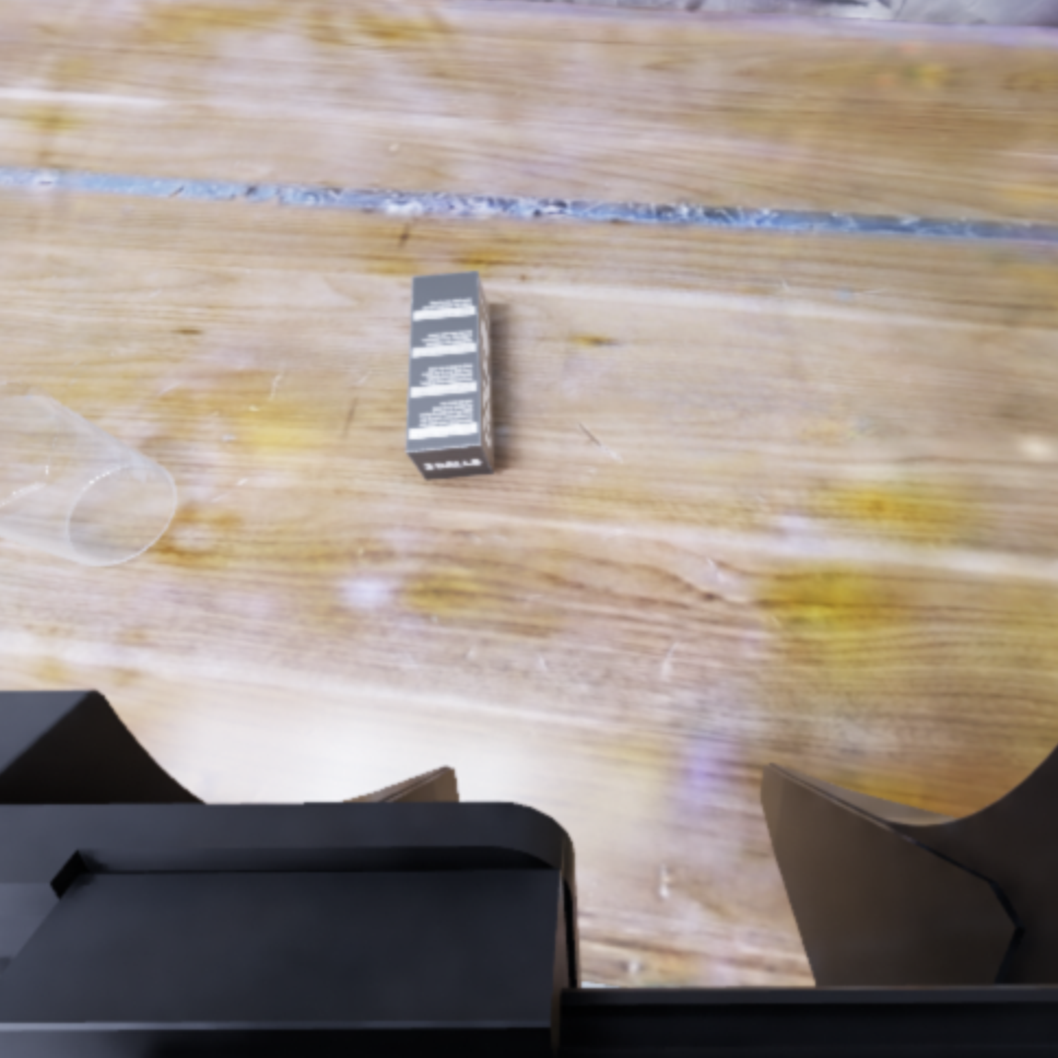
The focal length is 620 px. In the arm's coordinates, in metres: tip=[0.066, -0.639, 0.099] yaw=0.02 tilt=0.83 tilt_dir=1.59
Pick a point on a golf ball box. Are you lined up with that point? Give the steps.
Golf ball box: pixel (451, 359)
Going straight down, the gripper lands at: (612, 761)
Offset right in the image ≈ -0.095 m
Offset up in the image ≈ 0.223 m
Image right, in the arm's axes = (cos(yaw), sin(yaw)) = (cos(0.02), sin(0.02)) = (1.000, 0.020)
Image up, in the arm's axes = (-sin(yaw), cos(yaw)) = (-0.020, 1.000)
Move = offset right × image right + offset up × image up = -0.095 × (1.000, 0.020) + 0.223 × (-0.020, 1.000) = (-0.099, 0.221) m
Goal = tip + move = (0.066, -0.639) + (-0.099, 0.221) = (-0.033, -0.418) m
Distance to move = √((-0.099)² + 0.221²) = 0.242 m
Lined up (within 0.02 m)? 0.242 ≥ 0.02, so no
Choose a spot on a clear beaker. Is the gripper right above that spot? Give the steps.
Clear beaker: pixel (103, 514)
Going straight down, the gripper lands at: (612, 761)
Offset right in the image ≈ -0.273 m
Offset up in the image ≈ 0.124 m
Image right, in the arm's axes = (cos(yaw), sin(yaw)) = (cos(0.02), sin(0.02)) = (1.000, 0.020)
Image up, in the arm's axes = (-sin(yaw), cos(yaw)) = (-0.020, 1.000)
Move = offset right × image right + offset up × image up = -0.273 × (1.000, 0.020) + 0.124 × (-0.020, 1.000) = (-0.275, 0.119) m
Goal = tip + move = (0.066, -0.639) + (-0.275, 0.119) = (-0.209, -0.520) m
Distance to move = √((-0.275)² + 0.119²) = 0.300 m
Lined up (within 0.02 m)? 0.300 ≥ 0.02, so no
